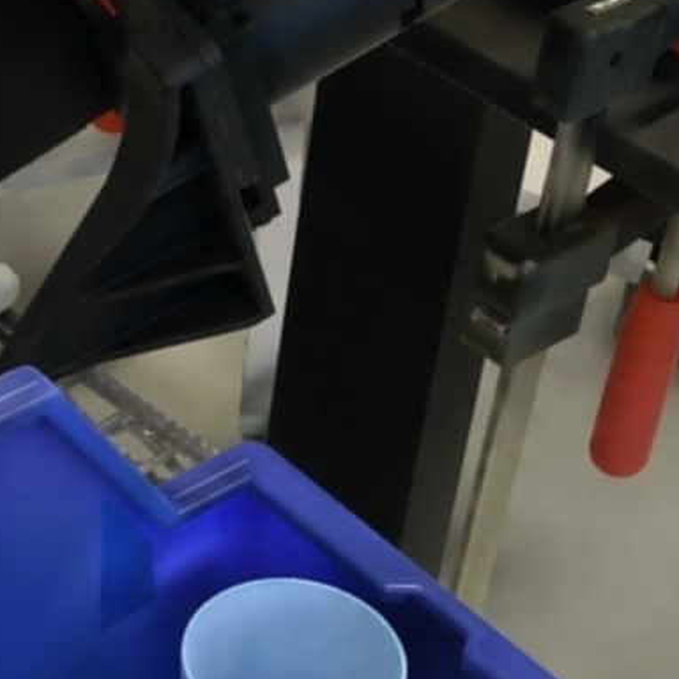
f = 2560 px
Work out which of the point at (71, 144) and the point at (50, 121) is closer to the camera.
=> The point at (50, 121)
distance from the point at (71, 144) to the point at (50, 121)?
=> 1107 millimeters
For this photo, is the point at (69, 43) or the point at (352, 220) closer to the camera?
=> The point at (69, 43)
What's the camera's distance to the point at (87, 366)?
=> 720 millimeters
Is the point at (174, 27) more remote from the camera than the point at (350, 437)?
=> No
The point at (69, 43) and the point at (174, 27): distance?
=> 110 millimeters
Any idea how far the point at (87, 366) is from the point at (352, 220)?
=> 314 millimeters
